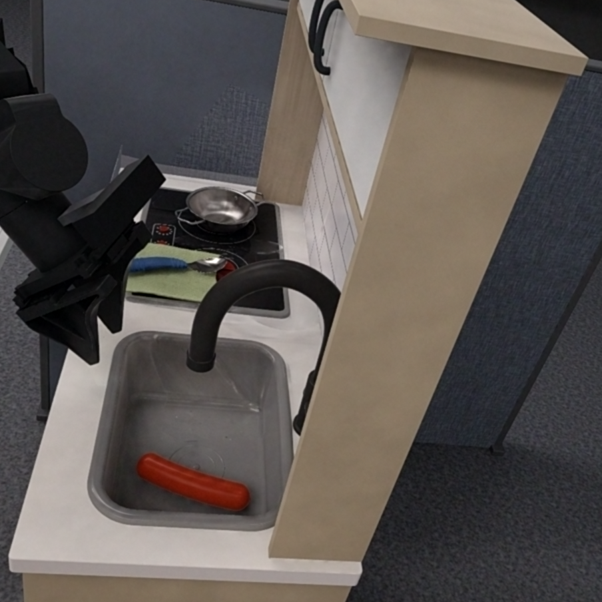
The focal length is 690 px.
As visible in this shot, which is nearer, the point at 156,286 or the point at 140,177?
the point at 140,177

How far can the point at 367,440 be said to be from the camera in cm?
49.5

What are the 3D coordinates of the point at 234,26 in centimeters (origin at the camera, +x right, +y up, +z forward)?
(-9.8, 40.4, 101.7)

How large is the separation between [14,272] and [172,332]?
1215 millimetres

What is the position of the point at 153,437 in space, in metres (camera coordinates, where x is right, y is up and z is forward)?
(-0.155, -0.143, 0.731)

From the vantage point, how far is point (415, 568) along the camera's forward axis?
1.343 m

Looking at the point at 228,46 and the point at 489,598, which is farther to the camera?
the point at 489,598

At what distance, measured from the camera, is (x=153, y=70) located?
1.046 metres

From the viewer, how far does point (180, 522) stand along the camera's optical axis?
0.578 metres

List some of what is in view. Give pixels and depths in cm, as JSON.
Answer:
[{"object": "silver metal cookware", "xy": [214, 215], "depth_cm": 98.1}, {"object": "spoon", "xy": [209, 267], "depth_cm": 87.2}, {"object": "hotdog", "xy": [204, 491], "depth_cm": 66.2}]

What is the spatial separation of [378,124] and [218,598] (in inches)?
16.59

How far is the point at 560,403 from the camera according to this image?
1.830 meters

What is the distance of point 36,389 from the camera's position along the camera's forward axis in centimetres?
151.4

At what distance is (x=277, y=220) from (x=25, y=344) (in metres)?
0.886

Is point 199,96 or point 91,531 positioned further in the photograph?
point 199,96

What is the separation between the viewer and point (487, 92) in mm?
345

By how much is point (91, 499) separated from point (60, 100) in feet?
2.309

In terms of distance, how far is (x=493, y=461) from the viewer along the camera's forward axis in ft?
5.297
